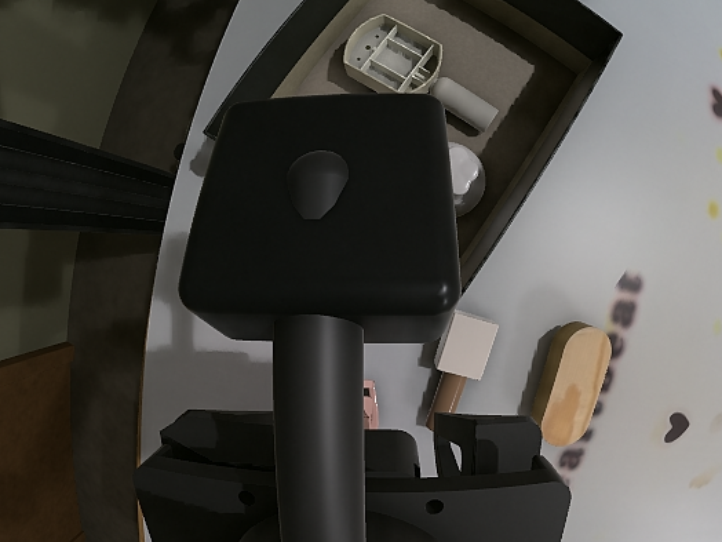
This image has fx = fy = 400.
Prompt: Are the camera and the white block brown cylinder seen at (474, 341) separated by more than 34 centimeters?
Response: no

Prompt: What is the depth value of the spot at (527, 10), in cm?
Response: 21.4

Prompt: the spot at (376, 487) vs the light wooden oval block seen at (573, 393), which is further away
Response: light wooden oval block seen at (573, 393)

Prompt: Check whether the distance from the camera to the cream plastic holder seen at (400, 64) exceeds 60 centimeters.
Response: no

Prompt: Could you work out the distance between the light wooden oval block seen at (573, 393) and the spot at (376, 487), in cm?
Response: 21.2

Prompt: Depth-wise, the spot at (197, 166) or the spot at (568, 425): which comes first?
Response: spot at (568, 425)

